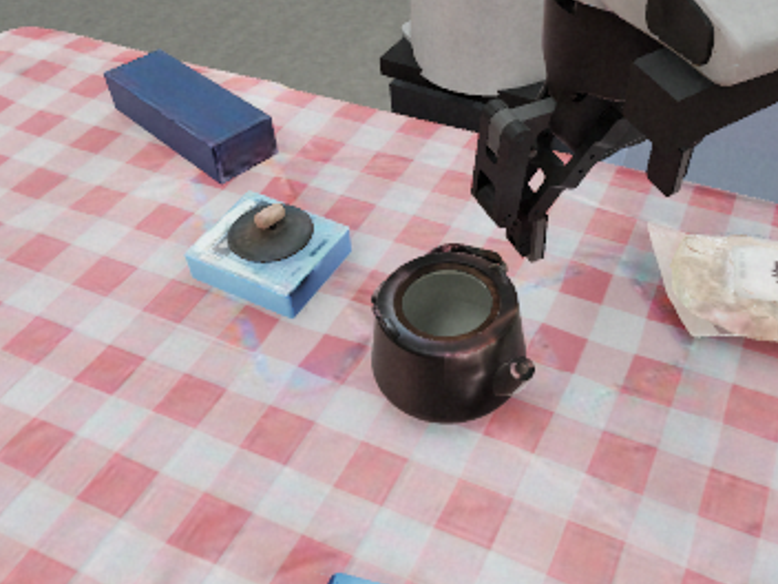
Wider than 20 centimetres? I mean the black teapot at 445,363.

no

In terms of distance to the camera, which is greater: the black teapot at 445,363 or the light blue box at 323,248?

the light blue box

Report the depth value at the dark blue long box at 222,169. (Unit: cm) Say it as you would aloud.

sixty-three centimetres

